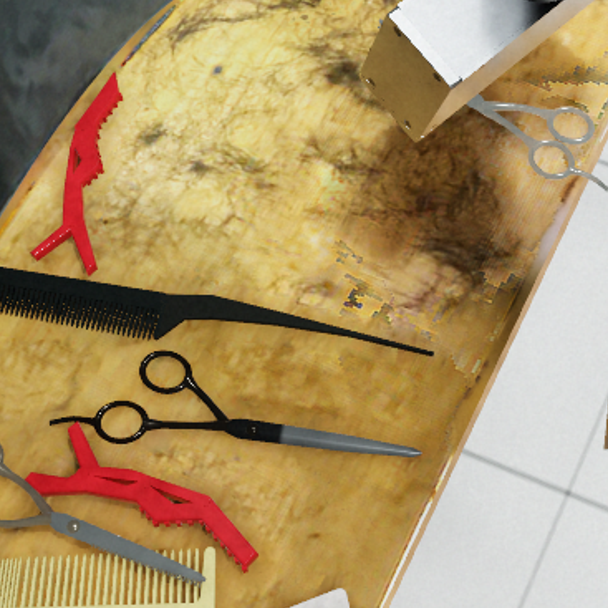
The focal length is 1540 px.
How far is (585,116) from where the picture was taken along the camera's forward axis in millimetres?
815

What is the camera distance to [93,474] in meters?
0.749

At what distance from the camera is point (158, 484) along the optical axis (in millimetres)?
743

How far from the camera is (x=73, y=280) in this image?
801 mm

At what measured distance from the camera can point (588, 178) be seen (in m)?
0.799

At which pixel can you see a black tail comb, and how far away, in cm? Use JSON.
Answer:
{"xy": [5, 284], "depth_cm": 80.5}

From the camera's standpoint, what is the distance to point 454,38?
0.658m

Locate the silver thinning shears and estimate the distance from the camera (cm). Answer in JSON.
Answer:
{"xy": [482, 106], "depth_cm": 82.2}

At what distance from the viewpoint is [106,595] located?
2.386ft

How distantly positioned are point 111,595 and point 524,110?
33.0 centimetres

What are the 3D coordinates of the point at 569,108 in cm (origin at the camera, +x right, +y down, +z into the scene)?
(14.3, -10.5, 81.8)

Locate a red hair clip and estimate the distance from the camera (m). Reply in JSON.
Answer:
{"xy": [91, 121], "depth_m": 0.839}

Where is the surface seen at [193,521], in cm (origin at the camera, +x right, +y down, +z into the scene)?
(-5.2, 10.2, 73.7)

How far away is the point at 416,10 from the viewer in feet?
2.161
